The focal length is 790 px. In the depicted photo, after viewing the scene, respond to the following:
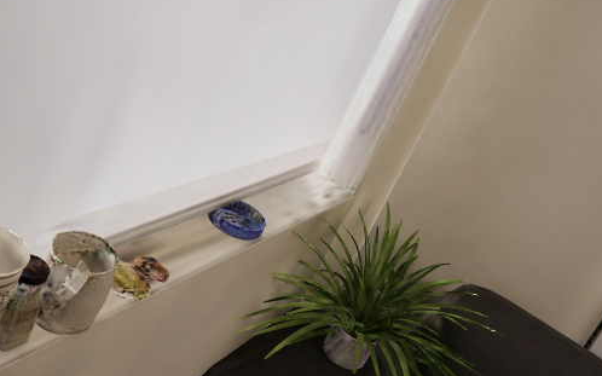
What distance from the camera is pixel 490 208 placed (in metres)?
1.942

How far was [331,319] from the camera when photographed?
1.559 meters

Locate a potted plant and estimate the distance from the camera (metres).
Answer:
(357,329), 1.594 metres

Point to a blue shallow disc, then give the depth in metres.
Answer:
(232, 215), 1.415 metres

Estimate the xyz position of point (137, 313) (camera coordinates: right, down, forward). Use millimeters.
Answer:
(-229, 175, 1094)

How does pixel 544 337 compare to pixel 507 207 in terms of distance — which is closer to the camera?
pixel 544 337

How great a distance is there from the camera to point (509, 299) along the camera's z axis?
1962 millimetres

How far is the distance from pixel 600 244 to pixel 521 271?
19.3cm

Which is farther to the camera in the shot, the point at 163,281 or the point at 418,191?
the point at 418,191

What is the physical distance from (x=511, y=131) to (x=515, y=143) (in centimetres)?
3.0

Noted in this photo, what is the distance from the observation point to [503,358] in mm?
1703

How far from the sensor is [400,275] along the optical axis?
5.344ft

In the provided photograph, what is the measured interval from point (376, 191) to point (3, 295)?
1234 mm

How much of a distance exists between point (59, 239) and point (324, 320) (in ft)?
2.276

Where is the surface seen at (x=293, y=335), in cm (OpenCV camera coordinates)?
(-1.5, 27.3, 146.6)

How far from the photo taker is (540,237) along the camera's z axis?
1.901 metres

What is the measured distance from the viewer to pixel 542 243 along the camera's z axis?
1902 millimetres

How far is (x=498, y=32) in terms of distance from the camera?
1856 millimetres

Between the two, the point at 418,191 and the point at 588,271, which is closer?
the point at 588,271
